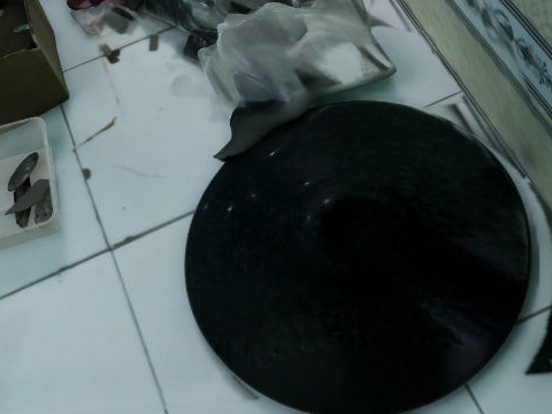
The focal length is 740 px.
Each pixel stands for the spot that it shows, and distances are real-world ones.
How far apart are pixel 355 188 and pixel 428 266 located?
13.0 centimetres

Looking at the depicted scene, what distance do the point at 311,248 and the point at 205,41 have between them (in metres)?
0.400

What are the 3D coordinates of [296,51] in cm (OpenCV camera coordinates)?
(2.7, -20.8, 99.3)

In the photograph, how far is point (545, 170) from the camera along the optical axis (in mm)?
898

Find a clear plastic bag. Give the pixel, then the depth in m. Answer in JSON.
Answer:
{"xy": [271, 83], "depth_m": 0.999}

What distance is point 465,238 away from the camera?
0.873m

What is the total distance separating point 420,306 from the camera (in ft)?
2.750

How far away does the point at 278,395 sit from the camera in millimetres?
831

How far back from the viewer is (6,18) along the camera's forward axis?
3.990 ft

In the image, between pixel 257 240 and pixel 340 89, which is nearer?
pixel 257 240

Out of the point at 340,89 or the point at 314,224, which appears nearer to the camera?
the point at 314,224

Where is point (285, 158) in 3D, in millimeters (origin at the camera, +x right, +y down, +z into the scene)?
(13, -64, 966)

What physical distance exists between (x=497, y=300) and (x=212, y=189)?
0.385 m

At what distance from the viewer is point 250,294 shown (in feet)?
2.883

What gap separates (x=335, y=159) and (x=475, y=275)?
229 mm

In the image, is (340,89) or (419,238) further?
(340,89)

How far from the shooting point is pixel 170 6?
3.727 ft

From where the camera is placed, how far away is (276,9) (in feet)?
3.340
